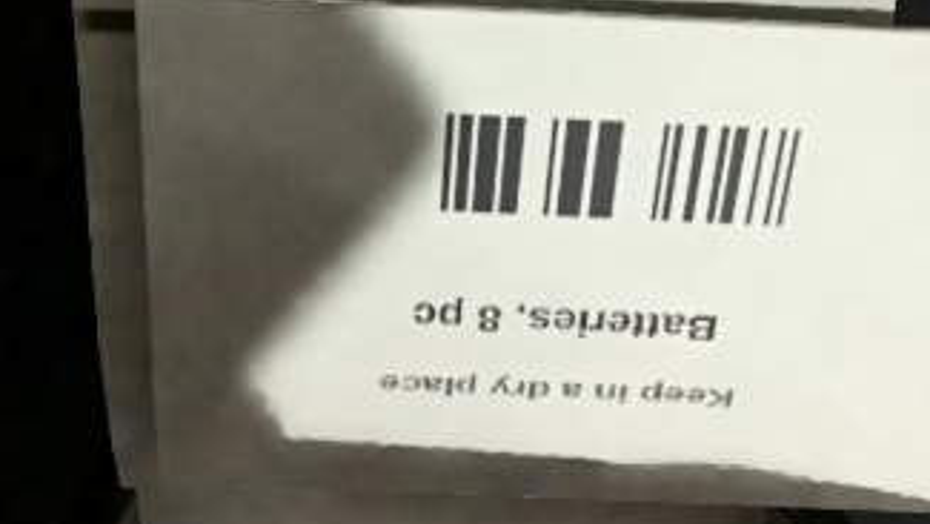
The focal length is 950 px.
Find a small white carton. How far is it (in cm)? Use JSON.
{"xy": [327, 304], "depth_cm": 9.3}
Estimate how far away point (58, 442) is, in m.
0.161
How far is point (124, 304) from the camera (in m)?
0.108
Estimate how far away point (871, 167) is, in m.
0.088
